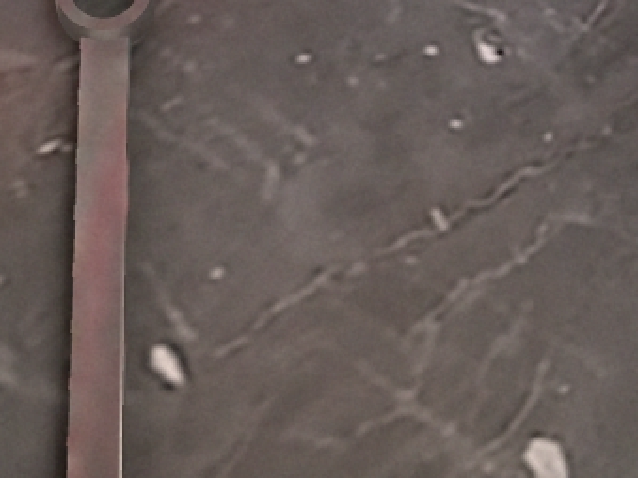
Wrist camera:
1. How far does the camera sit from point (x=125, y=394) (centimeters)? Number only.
15.1
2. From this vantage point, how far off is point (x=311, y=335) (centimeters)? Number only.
16.3
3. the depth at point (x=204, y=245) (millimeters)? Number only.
167
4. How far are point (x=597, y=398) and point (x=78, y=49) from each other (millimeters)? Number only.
103
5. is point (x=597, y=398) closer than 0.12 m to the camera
no
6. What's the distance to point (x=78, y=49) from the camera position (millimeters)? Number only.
178
